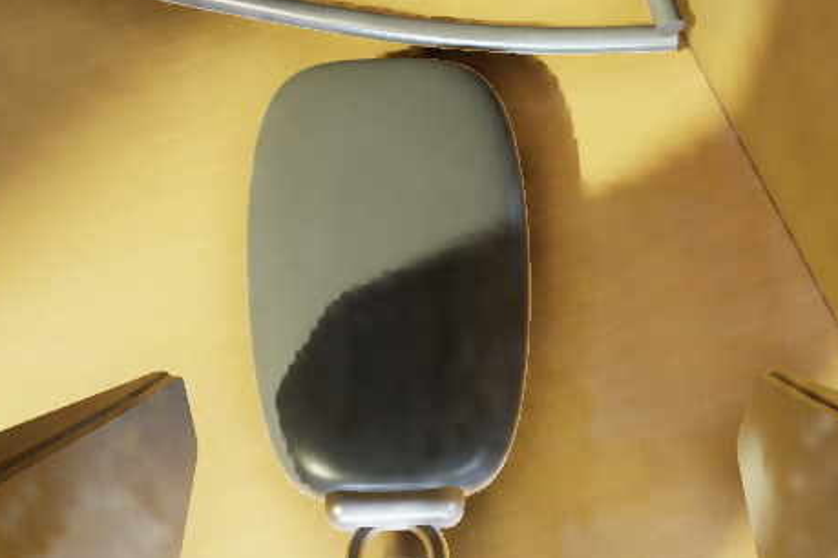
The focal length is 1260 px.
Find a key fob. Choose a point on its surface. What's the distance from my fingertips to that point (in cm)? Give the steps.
Where the fingertips would meet: at (468, 406), depth ≈ 12.0 cm
Key fob: at (411, 360), depth ≈ 13.6 cm
Forward = object depth − fingertip depth = 13.6 − 12.0 = 1.6 cm
Right of the fingertips ≈ -0.6 cm
Down from the fingertips ≈ -0.3 cm
Total distance = √(forward² + right² + down²) = √(1.6² + (-0.6)² + (-0.3)²) = 1.7 cm
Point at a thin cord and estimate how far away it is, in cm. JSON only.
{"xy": [360, 28], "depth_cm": 16.3}
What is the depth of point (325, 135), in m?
0.147
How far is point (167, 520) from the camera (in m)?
0.110
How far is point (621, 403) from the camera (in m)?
0.149
